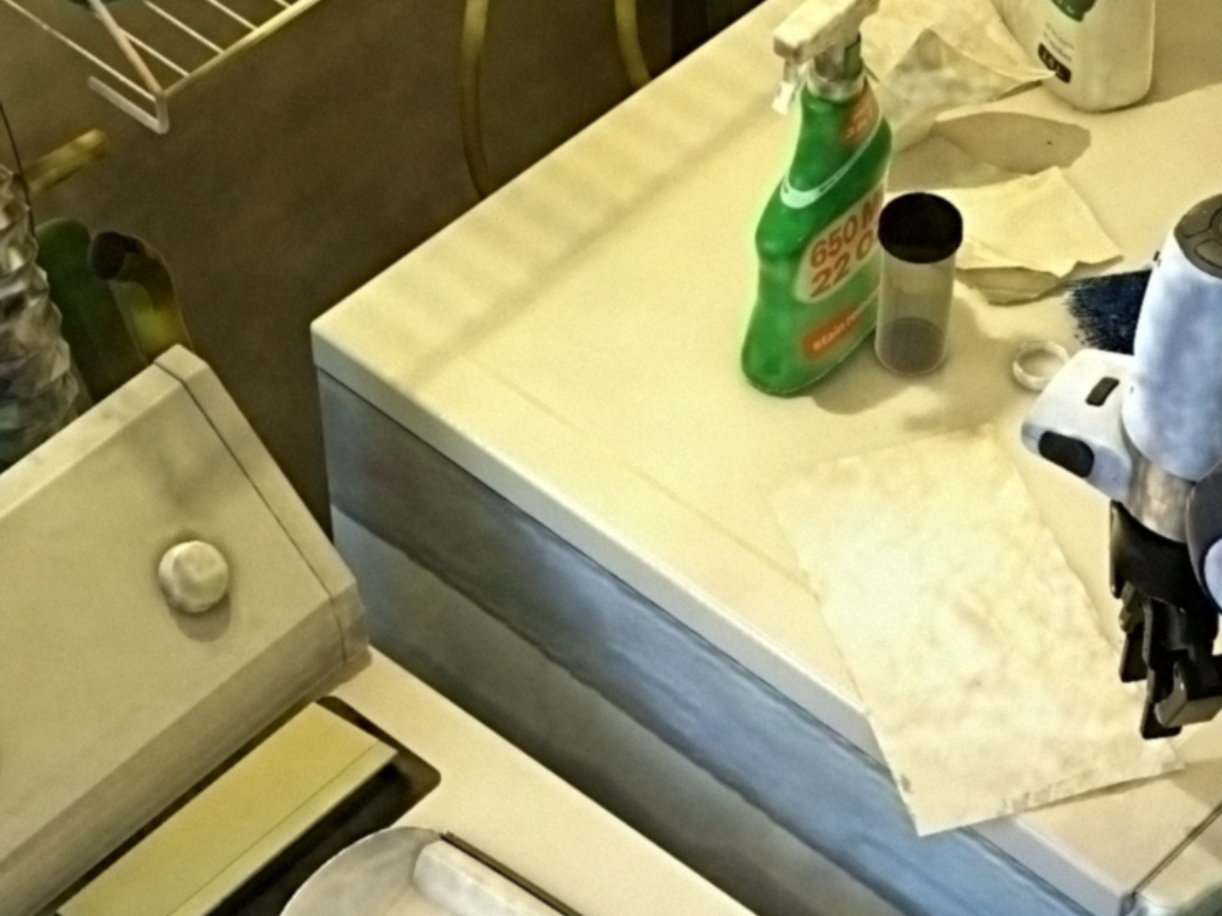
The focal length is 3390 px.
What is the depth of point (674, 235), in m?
2.143
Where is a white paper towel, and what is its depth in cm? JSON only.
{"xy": [996, 618], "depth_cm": 193.4}
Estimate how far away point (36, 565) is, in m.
1.902
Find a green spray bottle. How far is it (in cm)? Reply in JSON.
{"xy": [831, 295], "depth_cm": 202.0}
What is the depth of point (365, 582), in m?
2.243
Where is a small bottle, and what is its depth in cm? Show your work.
Position in the image: (906, 289)
Edges: (878, 309), (950, 314)
Span in pixels = √((950 − 878)² + (314 − 309)²) = 72 px
Real span ≈ 4.3 cm
Distance from the camera = focal length × real span / span in pixels = 3390 × 4.3 / 72 = 202.5 cm
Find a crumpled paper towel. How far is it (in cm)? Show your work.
Position in the image: (1013, 212)
Edges: (928, 29), (1027, 297)
Span in pixels = √((1027 − 928)² + (297 − 29)²) = 286 px
Real span ≈ 17.6 cm
Distance from the camera = focal length × real span / span in pixels = 3390 × 17.6 / 286 = 208.6 cm
